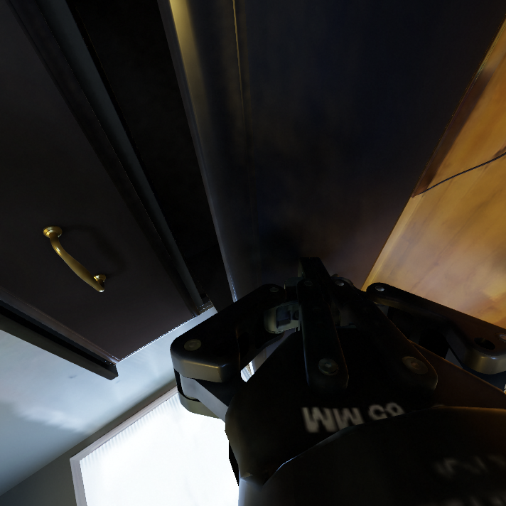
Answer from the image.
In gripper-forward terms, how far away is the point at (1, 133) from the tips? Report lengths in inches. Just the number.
3.4
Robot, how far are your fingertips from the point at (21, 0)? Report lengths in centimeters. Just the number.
28.2
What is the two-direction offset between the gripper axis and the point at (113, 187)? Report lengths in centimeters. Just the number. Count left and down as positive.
(20.7, -3.8)
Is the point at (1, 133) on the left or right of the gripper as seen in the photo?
left
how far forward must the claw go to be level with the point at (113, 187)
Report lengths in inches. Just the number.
5.9
